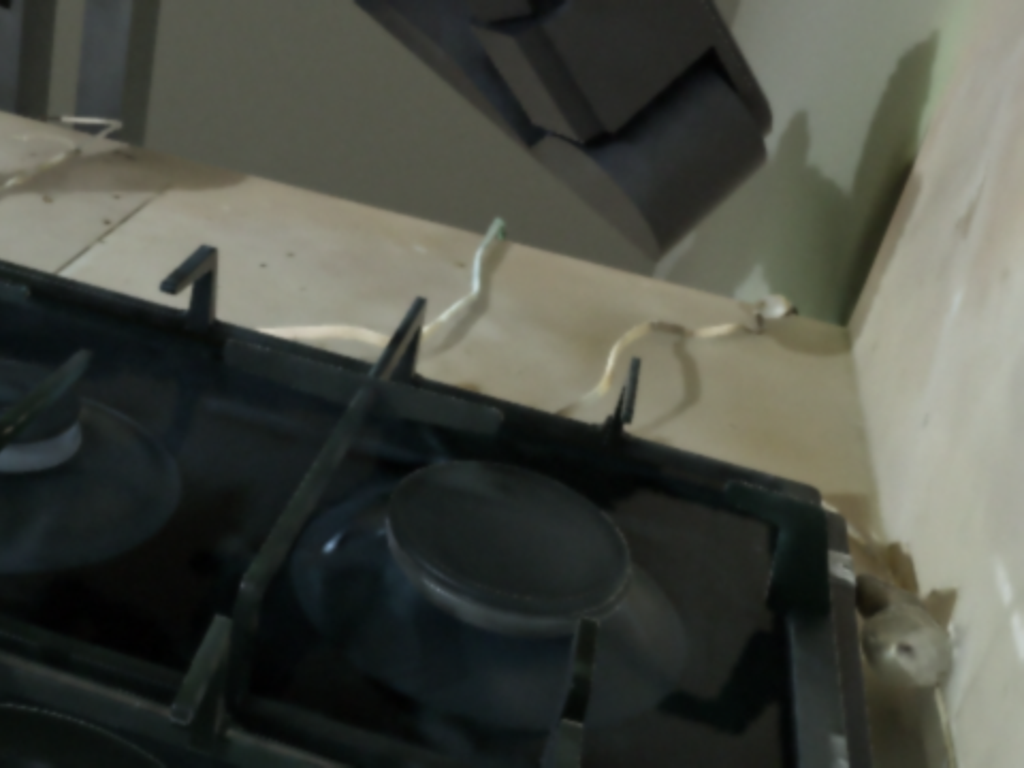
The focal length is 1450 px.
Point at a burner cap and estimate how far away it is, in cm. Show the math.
Pixel: (496, 542)
Edges: (390, 499), (627, 578)
Size in pixels = sqrt((627 - 390)^2 + (578 - 499)^2) = 250 px
Real size: about 9.1 cm
Depth = focal length * real size / size in pixels = 1450 * 9.1 / 250 = 52.8 cm
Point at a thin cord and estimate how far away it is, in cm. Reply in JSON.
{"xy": [764, 306], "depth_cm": 99.8}
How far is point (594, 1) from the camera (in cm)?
76.6
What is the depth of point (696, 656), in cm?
54.5
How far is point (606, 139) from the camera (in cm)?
81.6
